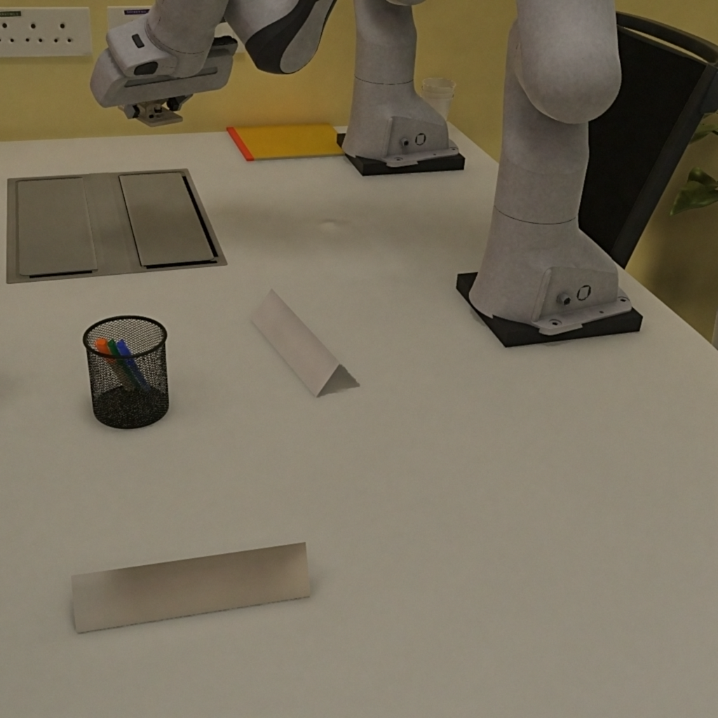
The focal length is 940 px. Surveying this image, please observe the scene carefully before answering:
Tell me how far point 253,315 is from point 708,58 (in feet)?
2.68

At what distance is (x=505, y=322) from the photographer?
124.5 cm

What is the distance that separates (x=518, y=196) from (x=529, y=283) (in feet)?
0.38

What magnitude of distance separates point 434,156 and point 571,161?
63.5cm

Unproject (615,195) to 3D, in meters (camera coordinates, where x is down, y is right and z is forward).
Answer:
(-0.264, 0.416, 1.525)

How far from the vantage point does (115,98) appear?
1.26 meters

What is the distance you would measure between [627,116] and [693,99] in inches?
5.97

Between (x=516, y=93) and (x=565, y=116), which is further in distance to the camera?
(x=516, y=93)

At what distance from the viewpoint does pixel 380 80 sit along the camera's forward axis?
1.69 metres

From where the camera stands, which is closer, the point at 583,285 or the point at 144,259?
the point at 583,285

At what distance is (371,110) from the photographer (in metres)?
1.71

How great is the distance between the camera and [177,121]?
4.414ft

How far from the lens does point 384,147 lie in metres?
1.73

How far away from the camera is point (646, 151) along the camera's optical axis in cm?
148.2

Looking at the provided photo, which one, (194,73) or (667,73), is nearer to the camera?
(194,73)

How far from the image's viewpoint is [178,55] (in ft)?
3.99

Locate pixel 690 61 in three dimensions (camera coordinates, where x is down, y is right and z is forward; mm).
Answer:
(-452, 503, 1429)
